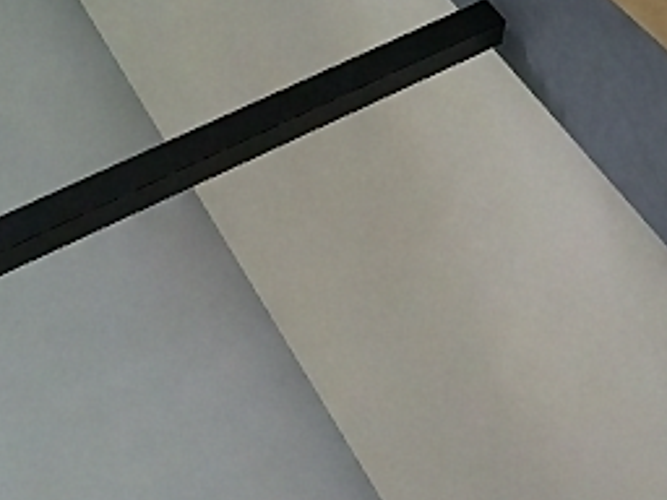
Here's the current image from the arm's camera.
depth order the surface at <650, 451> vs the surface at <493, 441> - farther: The surface at <493, 441>
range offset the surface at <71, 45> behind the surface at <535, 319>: 23 centimeters
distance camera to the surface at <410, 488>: 60 centimeters
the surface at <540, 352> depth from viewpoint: 46 centimeters
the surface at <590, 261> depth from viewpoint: 41 centimeters
